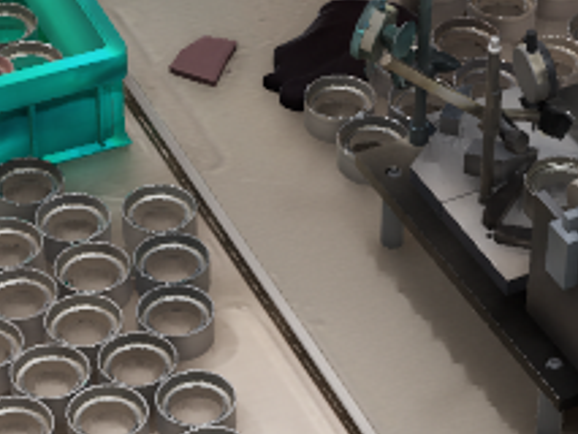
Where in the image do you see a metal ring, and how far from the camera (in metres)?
(147, 307), 2.497 metres

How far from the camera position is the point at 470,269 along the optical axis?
8.017 feet

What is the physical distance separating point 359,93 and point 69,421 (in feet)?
1.762

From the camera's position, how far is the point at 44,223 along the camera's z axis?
8.482ft

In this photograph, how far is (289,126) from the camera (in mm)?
2733

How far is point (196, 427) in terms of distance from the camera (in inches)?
93.15

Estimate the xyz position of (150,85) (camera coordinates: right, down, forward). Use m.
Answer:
(-0.139, -0.132, 2.782)

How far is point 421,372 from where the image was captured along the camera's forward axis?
97.05 inches

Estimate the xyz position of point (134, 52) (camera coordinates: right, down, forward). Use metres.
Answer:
(-0.157, -0.167, 2.823)

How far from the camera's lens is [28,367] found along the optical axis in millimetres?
2432

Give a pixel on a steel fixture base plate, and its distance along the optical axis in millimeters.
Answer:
(495, 145), 2446 millimeters

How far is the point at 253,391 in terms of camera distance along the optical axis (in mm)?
2444

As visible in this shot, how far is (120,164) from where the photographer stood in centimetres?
268.5

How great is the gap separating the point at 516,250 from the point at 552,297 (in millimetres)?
99
